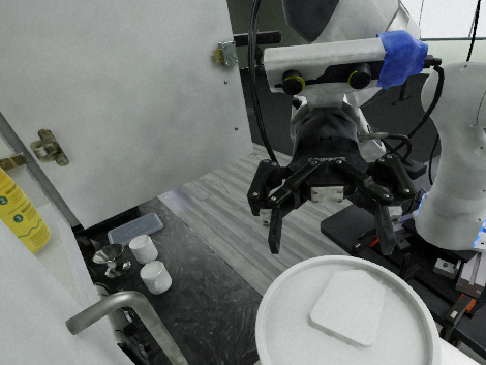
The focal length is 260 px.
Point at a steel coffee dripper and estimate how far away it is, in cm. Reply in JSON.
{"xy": [102, 255], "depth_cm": 99.9}
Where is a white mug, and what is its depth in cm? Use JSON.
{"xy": [142, 253], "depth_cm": 99.6}
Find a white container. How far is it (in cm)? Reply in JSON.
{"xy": [364, 320], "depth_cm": 11.7}
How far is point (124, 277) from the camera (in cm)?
98.8
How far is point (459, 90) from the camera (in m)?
0.480
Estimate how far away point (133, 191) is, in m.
0.517
